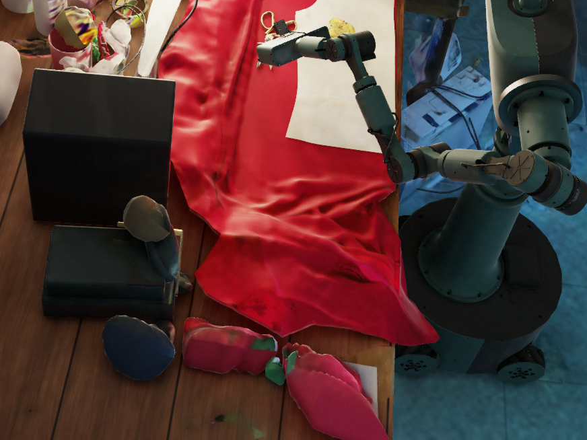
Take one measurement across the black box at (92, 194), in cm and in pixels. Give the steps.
Physical span: about 27.5 cm
Edge pixels: (30, 198), (168, 191)
Span in the image = sqrt((168 - 30)^2 + (198 - 191)^2) = 138 px
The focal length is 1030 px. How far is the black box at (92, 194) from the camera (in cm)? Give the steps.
Depth = focal length * physical span / span in the image = 1030 * 27.5 / 138 = 205.3 cm
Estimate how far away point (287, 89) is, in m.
2.433
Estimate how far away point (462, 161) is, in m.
2.011
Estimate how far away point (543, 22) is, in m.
2.042
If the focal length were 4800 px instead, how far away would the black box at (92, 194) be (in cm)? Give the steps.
Depth = focal length * physical span / span in the image = 4800 * 27.5 / 138 = 956.5 cm
